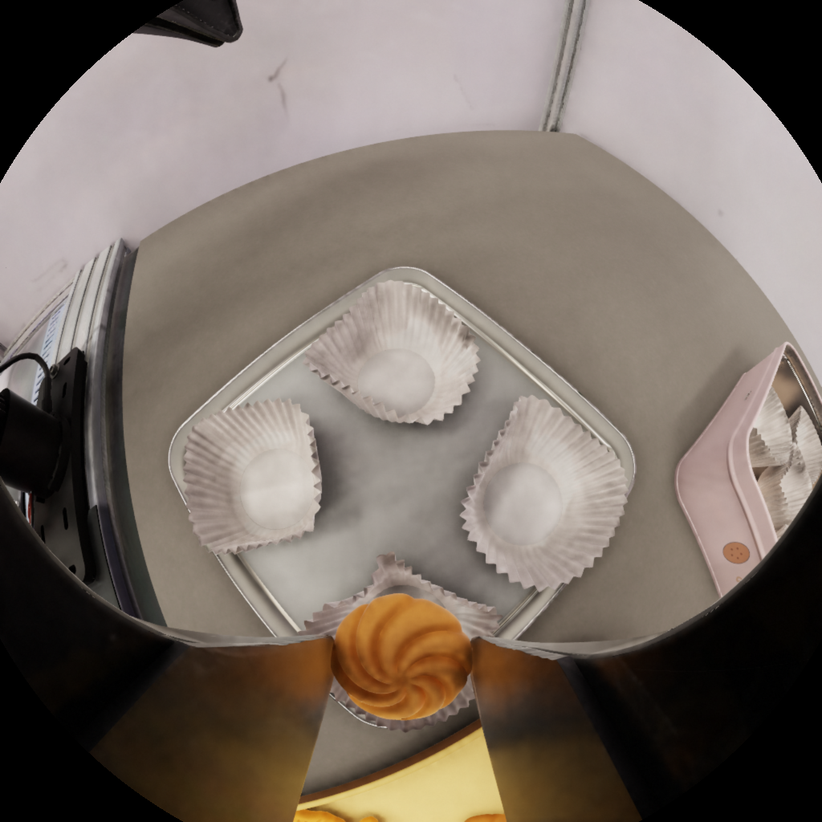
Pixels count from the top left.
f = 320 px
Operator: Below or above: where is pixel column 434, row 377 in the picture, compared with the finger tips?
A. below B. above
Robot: B
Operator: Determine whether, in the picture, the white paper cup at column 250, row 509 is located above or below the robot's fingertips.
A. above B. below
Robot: A
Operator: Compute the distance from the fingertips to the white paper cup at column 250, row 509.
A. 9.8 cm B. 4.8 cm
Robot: A
